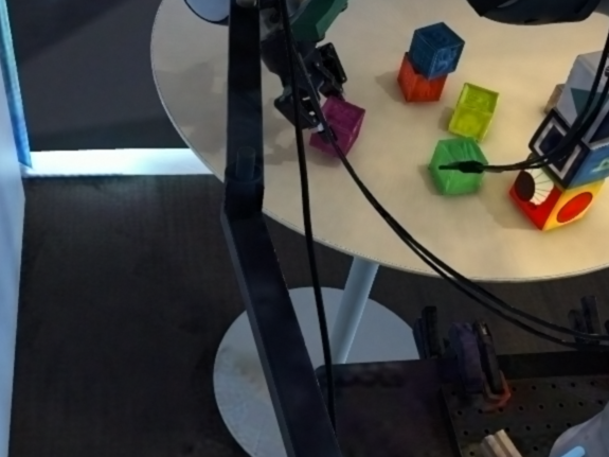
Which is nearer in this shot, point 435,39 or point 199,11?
point 199,11

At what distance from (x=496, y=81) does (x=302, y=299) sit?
1.11 m

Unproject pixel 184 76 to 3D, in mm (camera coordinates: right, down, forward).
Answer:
(-182, -231, 1234)

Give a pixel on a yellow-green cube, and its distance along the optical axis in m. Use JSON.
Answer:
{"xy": [472, 113], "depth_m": 1.200}

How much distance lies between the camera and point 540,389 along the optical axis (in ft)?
3.25

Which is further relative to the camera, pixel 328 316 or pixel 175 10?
pixel 328 316

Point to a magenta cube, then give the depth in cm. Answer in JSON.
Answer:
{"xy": [343, 119], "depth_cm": 111.6}

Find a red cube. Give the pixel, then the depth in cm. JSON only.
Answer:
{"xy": [412, 81], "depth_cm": 123.3}

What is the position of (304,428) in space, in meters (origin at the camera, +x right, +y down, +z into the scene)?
(0.000, 0.106, 0.431)

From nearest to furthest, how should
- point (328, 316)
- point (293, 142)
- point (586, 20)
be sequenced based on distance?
point (293, 142), point (586, 20), point (328, 316)

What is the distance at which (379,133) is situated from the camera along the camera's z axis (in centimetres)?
121.1

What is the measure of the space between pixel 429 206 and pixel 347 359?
1134 mm

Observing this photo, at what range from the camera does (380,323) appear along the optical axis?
2285 millimetres

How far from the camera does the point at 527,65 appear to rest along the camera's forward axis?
1.37 m

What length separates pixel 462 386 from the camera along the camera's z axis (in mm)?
966

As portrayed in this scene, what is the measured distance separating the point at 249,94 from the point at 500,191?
678 mm

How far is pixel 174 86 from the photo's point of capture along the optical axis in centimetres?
121.7

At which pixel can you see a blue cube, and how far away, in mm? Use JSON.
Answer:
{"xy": [425, 51], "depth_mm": 1201}

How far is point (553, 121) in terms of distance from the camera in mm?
1050

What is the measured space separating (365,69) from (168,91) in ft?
1.05

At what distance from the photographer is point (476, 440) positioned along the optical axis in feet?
3.07
